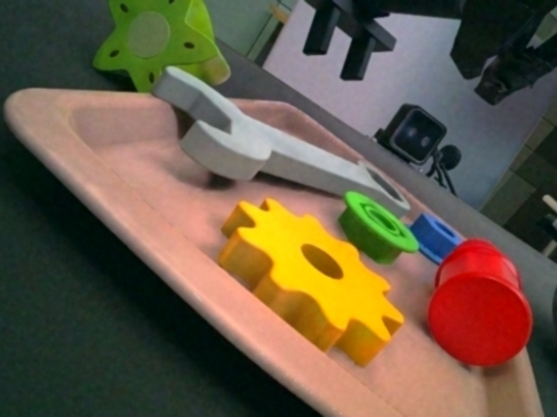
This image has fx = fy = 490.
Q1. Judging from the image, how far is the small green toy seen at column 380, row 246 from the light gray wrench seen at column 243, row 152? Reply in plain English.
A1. That's roughly 2.6 inches.

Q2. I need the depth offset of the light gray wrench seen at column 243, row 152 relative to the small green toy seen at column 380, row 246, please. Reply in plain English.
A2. Approximately -1.4 inches.

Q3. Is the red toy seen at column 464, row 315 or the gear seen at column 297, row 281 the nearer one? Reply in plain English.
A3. the gear

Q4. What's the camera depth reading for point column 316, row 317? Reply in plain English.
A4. It's roughly 4.3 inches from the lens.

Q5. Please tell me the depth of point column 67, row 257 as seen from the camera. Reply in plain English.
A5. Approximately 3.7 inches.

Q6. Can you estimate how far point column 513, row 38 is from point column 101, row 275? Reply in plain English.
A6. approx 6.5 inches

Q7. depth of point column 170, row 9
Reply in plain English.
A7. Approximately 7.0 inches.

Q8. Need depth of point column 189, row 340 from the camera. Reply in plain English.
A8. 3.7 inches or so.

